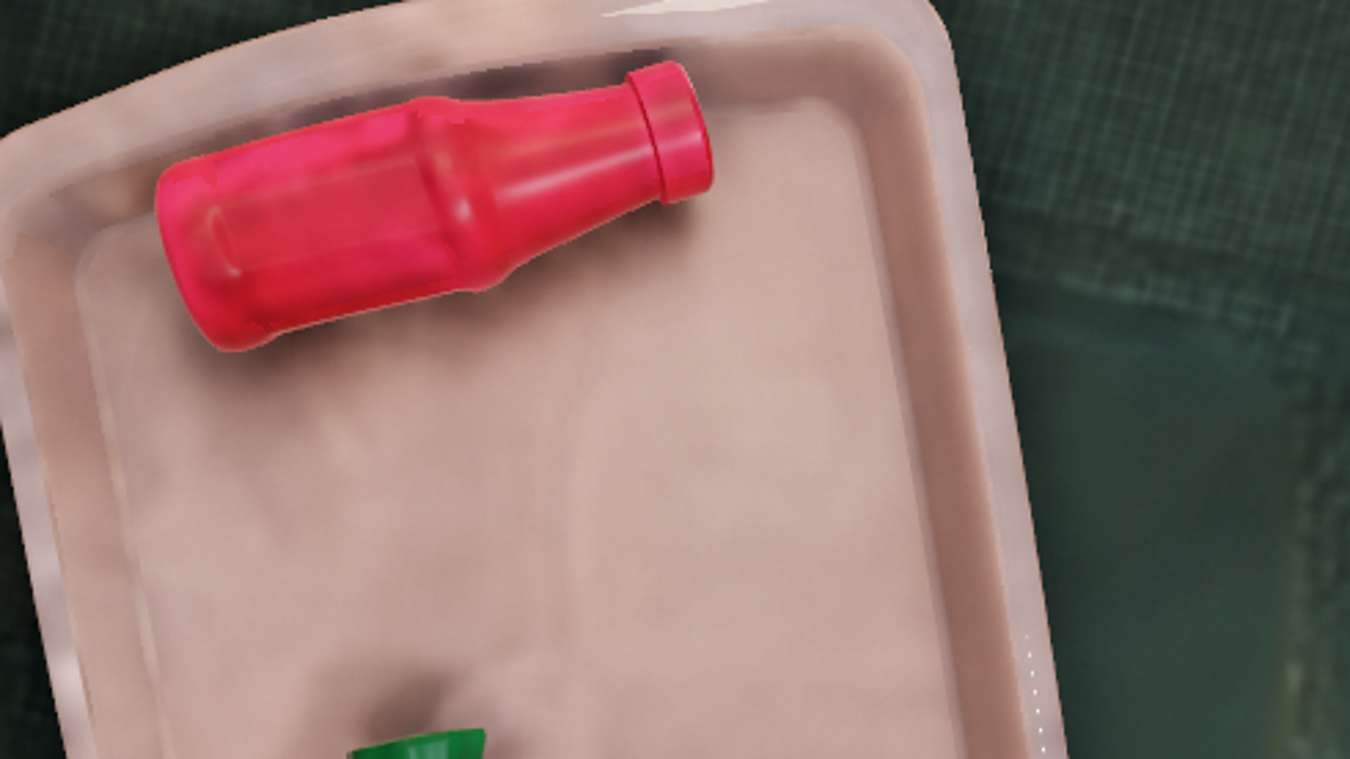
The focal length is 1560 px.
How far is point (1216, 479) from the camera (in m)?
0.249
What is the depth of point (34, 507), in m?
0.237
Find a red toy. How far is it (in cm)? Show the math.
Location: (611, 155)
Opposite edges: (167, 265), (706, 129)
Size in the image = sqrt((706 - 167)^2 + (265 - 129)^2) = 556 px
Physical size: about 7.7 cm
Distance from the camera = focal length * physical size / size in the image = 1560 * 7.7 / 556 = 21.6 cm
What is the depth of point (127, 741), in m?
0.245
